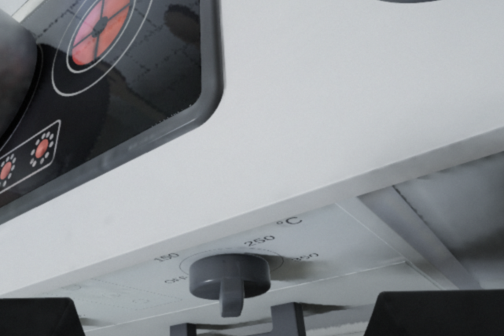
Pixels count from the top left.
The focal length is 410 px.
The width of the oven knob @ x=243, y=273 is 3.8 cm.
